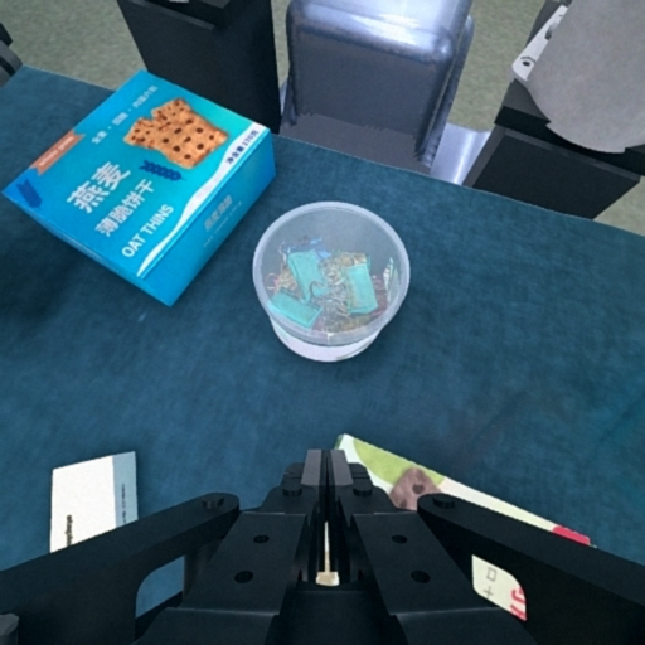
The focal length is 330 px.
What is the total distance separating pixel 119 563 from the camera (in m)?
0.056

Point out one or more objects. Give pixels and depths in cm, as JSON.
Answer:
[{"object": "blue cookie box", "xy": [137, 166], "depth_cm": 25.8}]

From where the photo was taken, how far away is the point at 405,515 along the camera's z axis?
61 mm

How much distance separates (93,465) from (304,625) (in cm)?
22.0

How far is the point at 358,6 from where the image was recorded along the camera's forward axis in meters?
0.375

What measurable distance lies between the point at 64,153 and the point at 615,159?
0.503 m

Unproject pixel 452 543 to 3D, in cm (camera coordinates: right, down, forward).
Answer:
(2.7, 4.5, 6.8)

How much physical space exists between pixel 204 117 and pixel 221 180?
6.8 centimetres

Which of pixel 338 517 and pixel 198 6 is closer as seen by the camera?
pixel 338 517

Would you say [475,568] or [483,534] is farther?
[475,568]

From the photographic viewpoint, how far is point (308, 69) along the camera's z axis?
1.415ft

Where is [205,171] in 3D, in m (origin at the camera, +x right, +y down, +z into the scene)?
(-0.090, -0.117, 0.259)

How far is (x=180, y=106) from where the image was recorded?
282 millimetres

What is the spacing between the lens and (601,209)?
377 mm

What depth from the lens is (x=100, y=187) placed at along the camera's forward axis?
0.251 meters

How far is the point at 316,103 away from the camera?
1.546 ft

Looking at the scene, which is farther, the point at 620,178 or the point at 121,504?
the point at 620,178

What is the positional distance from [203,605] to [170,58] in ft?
2.001
